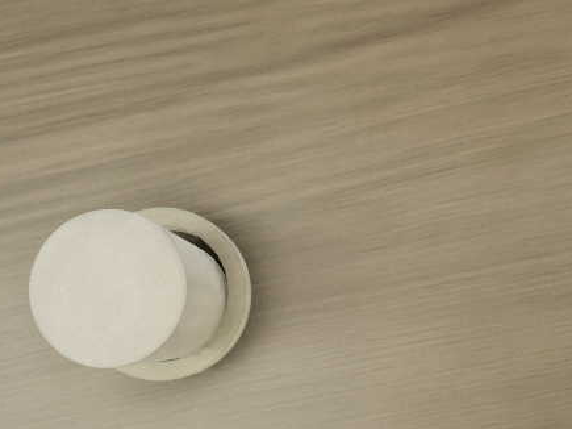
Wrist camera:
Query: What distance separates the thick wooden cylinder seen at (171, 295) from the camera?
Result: 24.8 cm
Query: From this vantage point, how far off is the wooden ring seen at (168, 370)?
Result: 32.3 cm
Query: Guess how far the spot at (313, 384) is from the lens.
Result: 33.8 cm
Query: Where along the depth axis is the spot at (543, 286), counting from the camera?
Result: 33.7 cm
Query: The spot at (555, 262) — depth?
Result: 33.7 cm
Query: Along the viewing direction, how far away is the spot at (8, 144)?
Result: 34.7 cm
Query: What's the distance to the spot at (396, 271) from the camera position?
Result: 33.9 cm
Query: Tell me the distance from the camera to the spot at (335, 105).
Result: 34.4 cm
